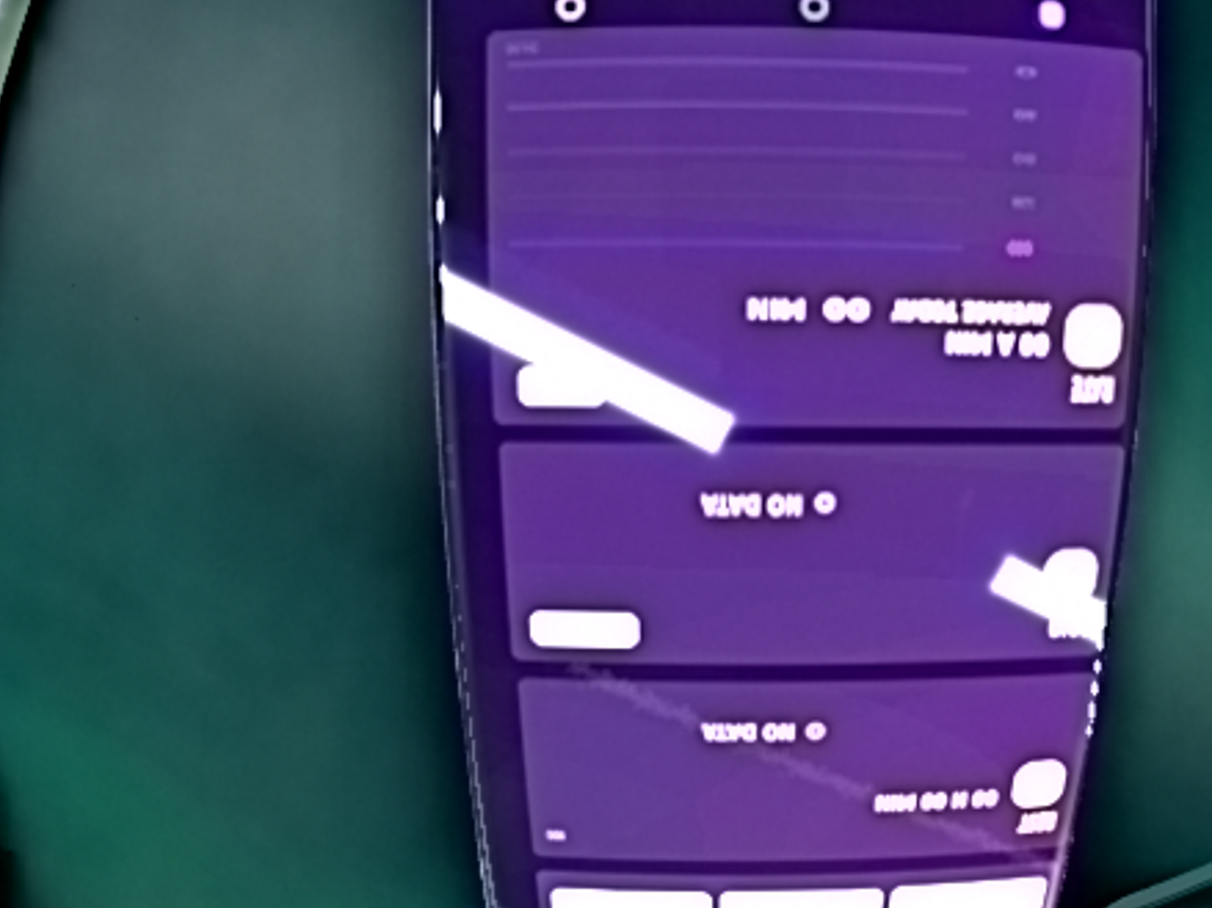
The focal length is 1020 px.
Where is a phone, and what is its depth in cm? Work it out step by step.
Pixel: (782, 382)
Opposite edges: (442, 502), (1128, 502)
Apparent size = 1128 − 442 = 686 px
Physical size ≈ 7.4 cm
Distance = focal length × physical size / apparent size = 1020 × 7.4 / 686 = 11.0 cm
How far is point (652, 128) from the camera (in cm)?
9.5
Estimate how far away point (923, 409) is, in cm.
10.2
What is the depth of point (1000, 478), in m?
0.10
